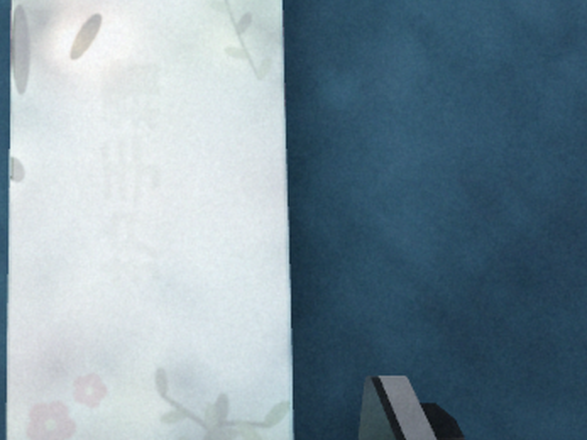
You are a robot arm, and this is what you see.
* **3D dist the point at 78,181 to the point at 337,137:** 3.1 inches
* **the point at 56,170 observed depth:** 7.5 inches
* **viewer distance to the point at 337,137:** 9.7 inches
